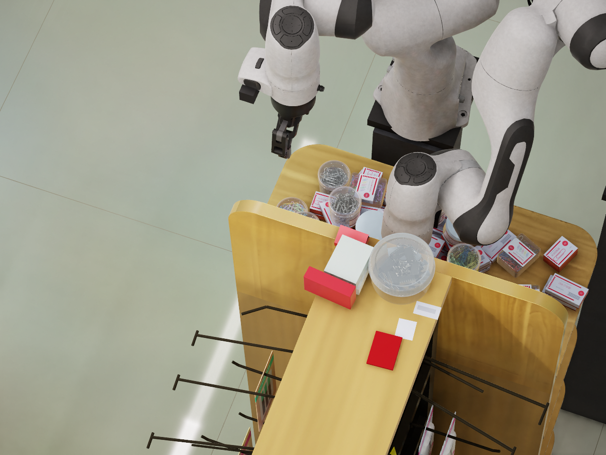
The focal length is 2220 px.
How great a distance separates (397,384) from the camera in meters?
3.586

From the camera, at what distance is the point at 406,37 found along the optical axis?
12.560 feet

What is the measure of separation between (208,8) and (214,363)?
936 millimetres

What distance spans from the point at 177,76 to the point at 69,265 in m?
0.553

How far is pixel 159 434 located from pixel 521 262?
4.015 feet

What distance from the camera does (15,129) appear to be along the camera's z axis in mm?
5270

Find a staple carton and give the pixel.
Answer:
(559, 287)

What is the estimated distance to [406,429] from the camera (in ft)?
12.773

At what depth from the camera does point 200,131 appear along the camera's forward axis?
5.256 meters

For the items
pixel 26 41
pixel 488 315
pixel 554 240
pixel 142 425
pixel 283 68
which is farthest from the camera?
pixel 26 41

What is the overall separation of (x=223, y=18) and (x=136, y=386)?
3.215ft

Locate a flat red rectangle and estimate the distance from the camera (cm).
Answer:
(383,354), 360.4 cm

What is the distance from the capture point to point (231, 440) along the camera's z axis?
4.910 metres

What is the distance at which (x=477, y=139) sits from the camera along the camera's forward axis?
5229mm

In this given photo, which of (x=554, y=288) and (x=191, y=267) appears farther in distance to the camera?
(x=191, y=267)

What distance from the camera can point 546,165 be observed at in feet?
17.042

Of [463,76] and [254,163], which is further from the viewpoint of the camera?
[254,163]

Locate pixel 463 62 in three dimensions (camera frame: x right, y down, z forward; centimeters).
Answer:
(29.9, -30.7, 414.2)

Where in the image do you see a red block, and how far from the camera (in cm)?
(335, 287), 360.8 cm

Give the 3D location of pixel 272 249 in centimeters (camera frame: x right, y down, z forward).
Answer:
(-5.3, 3.8, 383.3)
